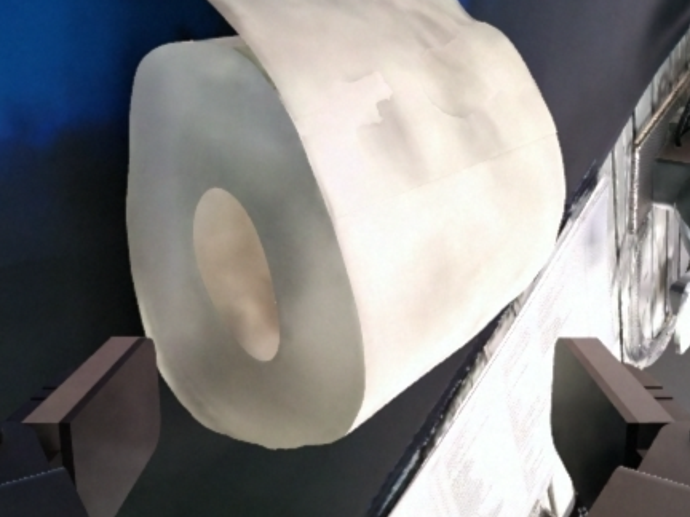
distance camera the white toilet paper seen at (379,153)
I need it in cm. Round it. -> 17 centimetres
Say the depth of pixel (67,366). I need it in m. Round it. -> 0.21 metres
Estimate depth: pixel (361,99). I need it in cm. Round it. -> 17 centimetres
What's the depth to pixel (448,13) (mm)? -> 219 millimetres
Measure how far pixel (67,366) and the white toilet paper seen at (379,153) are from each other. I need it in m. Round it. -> 0.12 metres
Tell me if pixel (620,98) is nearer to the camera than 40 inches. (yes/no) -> yes
